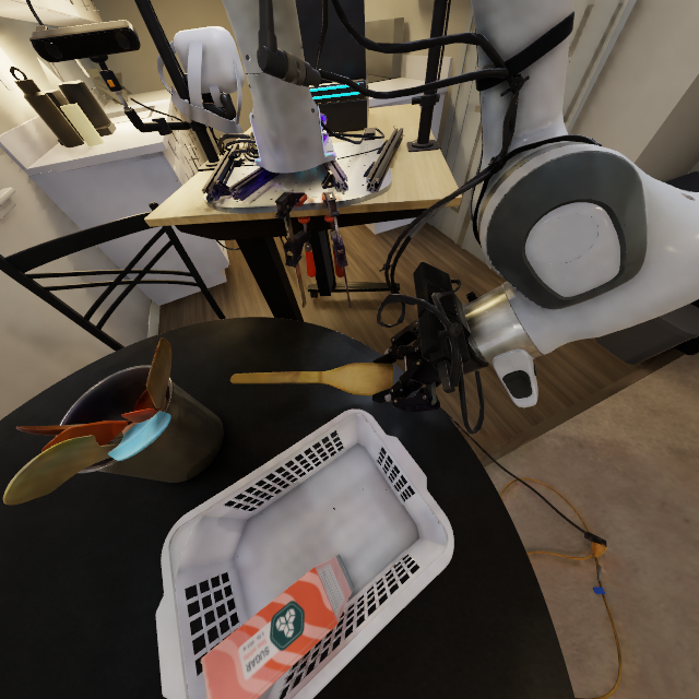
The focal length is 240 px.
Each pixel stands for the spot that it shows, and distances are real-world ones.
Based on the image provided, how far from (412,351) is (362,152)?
0.623 m

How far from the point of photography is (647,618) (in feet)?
2.513

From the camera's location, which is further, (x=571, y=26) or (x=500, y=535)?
(x=500, y=535)

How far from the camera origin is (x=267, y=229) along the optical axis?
59.3 cm

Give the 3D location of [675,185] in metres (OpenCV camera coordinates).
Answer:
(1.504, -0.758, 1.104)

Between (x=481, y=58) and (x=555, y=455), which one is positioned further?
(x=555, y=455)

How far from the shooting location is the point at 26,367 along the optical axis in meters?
0.839

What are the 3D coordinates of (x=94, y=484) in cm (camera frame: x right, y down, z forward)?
(-44.6, 23.6, 41.9)

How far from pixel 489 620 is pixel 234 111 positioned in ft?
3.802

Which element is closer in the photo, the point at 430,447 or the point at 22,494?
the point at 22,494

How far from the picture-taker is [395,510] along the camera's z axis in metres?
0.358

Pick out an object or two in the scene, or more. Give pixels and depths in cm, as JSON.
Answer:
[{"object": "pink sugar box", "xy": [263, 655], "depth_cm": 17.6}, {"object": "wooden spatula", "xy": [157, 387], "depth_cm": 24.4}, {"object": "white basket", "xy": [351, 511], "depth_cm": 36.2}, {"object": "olive-beige utensil", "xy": [32, 483], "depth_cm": 19.3}, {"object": "headset", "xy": [201, 56], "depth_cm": 57.3}, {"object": "light blue utensil", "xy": [151, 428], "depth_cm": 24.7}]

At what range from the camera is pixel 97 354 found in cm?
114.8

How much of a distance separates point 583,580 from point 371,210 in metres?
1.369

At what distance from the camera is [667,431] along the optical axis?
3.539 ft

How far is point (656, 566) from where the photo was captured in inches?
32.79

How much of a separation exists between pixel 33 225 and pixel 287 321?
144.3 cm

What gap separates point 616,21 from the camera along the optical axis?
0.913 metres
